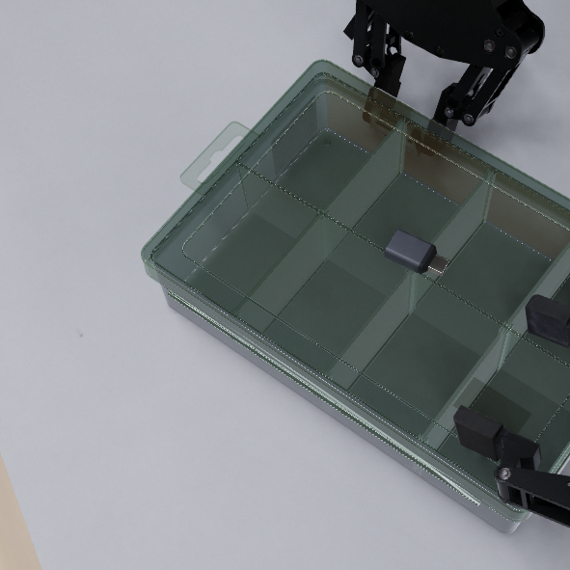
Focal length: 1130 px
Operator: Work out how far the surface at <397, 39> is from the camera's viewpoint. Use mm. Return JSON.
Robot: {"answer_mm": 552}
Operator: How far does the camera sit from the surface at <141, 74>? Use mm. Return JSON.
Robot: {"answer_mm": 600}
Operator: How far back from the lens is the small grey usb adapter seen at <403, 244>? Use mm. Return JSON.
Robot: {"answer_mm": 474}
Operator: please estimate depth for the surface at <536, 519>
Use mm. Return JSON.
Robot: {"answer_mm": 472}
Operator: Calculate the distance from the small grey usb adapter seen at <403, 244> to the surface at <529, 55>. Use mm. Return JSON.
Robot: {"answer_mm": 175}
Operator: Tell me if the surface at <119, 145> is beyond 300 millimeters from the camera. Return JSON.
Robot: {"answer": true}
